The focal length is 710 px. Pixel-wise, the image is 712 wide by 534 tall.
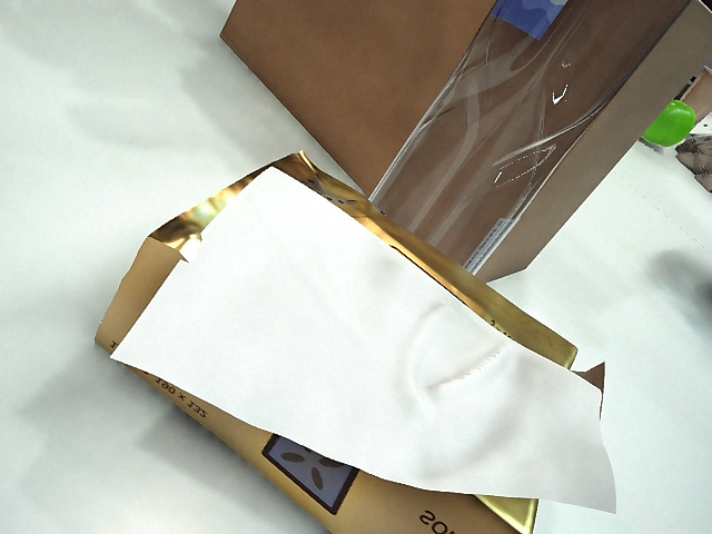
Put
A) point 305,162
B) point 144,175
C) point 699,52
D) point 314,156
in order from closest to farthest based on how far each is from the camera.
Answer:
point 305,162, point 144,175, point 699,52, point 314,156

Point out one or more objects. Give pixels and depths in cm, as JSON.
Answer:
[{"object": "tissue pack", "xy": [326, 346], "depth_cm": 19.1}]

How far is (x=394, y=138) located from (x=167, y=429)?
22.5cm

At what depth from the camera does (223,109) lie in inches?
15.45

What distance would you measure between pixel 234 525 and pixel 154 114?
0.22 metres

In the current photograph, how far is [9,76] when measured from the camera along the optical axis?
31.0 centimetres

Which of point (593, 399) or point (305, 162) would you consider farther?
point (305, 162)

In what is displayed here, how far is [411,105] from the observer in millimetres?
380

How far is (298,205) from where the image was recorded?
8.78 inches

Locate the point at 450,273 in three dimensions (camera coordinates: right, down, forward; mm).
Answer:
(33, 2, 252)

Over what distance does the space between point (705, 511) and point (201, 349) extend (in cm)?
27.6

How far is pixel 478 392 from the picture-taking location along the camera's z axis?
0.640 feet

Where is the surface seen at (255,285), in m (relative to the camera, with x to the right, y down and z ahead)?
(-0.028, 0.005, 0.196)

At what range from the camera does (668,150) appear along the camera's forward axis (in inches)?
41.85

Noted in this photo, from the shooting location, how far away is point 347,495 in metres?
0.21

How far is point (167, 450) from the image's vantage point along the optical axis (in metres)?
0.21

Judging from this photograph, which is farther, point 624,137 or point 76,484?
point 624,137

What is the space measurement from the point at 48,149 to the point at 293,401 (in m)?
0.17
